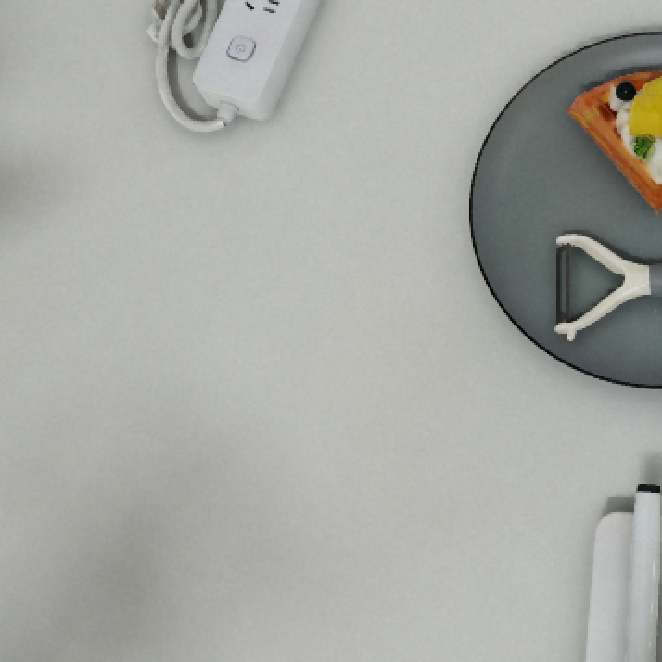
### Is the gap between the camera and the white electrical accessory @ (178, 0) smaller than 40 centimeters? Answer yes or no.
no

### Give the 3D distance separating the white electrical accessory @ (178, 0) and the white power strip @ (232, 84). A rough figure will do.
Around 8 centimeters, point to point.

### In this picture, how far from the camera is the white power strip @ (232, 84)? A rough figure will do.
Estimated at 93 centimeters.

